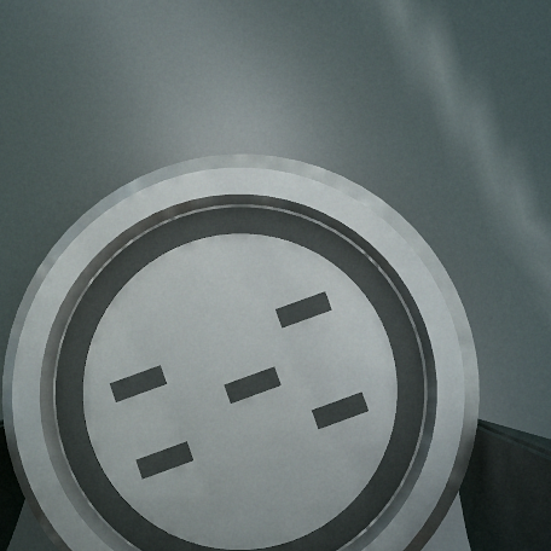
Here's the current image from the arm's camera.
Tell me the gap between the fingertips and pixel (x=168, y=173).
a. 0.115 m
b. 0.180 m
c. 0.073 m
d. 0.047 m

d. 0.047 m

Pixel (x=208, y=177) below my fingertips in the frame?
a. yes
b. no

b. no

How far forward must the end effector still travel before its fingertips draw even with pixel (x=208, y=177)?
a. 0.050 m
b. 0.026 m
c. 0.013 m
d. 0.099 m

c. 0.013 m

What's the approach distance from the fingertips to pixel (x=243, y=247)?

0.008 m

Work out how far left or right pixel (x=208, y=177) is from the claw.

left 0.004 m

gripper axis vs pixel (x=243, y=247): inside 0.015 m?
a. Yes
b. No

b. No

